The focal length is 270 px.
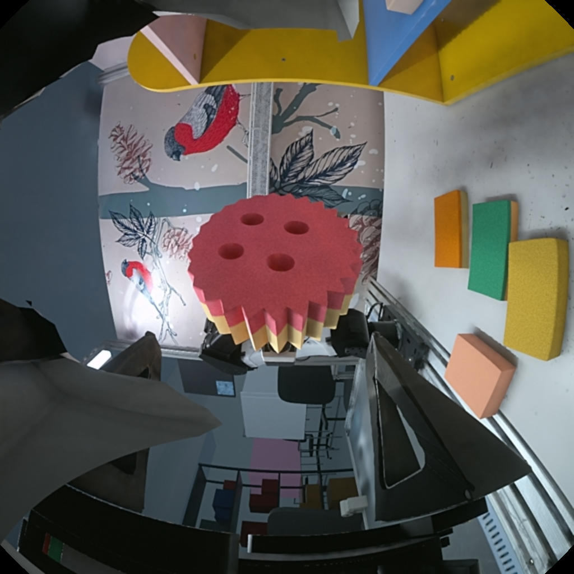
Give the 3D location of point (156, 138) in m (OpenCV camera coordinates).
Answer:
(-0.412, -0.469, 0.681)

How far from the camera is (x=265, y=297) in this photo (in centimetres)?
12.5

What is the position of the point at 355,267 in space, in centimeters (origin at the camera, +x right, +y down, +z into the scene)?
(3.7, -1.1, 14.0)

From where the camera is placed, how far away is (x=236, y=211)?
0.548 feet

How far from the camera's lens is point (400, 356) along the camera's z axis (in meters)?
0.087

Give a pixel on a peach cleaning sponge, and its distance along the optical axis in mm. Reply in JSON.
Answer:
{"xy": [484, 375], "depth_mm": 235}

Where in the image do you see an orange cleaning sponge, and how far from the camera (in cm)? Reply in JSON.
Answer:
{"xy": [447, 230], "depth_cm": 34.3}

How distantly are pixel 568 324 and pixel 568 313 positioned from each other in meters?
0.010

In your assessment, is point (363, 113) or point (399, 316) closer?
point (399, 316)

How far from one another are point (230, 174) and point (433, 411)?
2.580 feet

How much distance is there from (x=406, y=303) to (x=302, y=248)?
468mm

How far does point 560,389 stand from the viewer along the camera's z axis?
14.1cm

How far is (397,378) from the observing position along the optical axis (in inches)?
2.91

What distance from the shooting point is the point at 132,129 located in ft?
2.181

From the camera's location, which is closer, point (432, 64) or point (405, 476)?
point (405, 476)

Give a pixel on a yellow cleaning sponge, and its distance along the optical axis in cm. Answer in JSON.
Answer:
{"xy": [535, 325], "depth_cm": 16.9}

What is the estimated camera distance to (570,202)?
13.4 centimetres

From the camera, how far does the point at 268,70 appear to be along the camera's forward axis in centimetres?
29.7

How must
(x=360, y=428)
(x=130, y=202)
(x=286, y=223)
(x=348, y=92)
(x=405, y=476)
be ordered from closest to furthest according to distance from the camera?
(x=405, y=476) → (x=286, y=223) → (x=348, y=92) → (x=130, y=202) → (x=360, y=428)

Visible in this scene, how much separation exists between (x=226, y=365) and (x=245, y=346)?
0.194 feet
